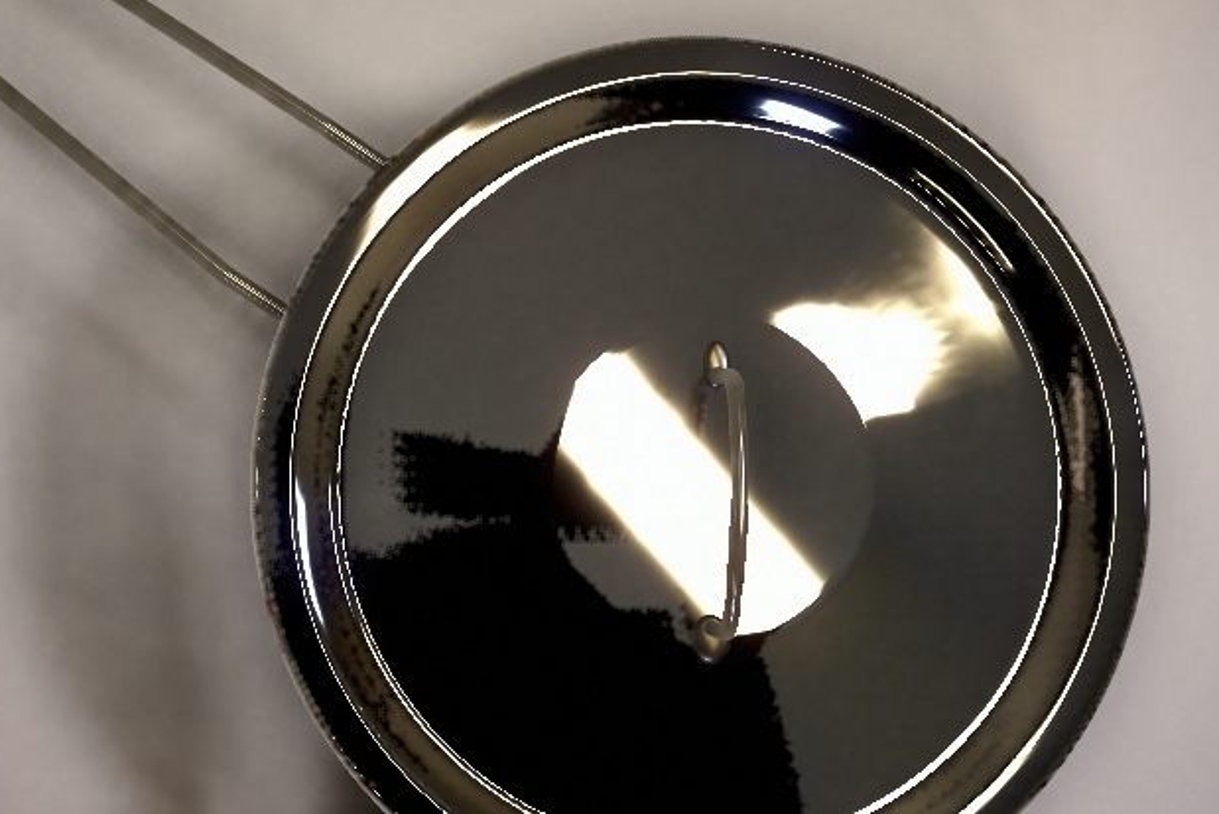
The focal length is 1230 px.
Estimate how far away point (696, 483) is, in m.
0.13
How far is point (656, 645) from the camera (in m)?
0.13
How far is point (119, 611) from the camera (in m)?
0.16
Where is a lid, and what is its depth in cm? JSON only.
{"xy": [548, 503], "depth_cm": 13.4}
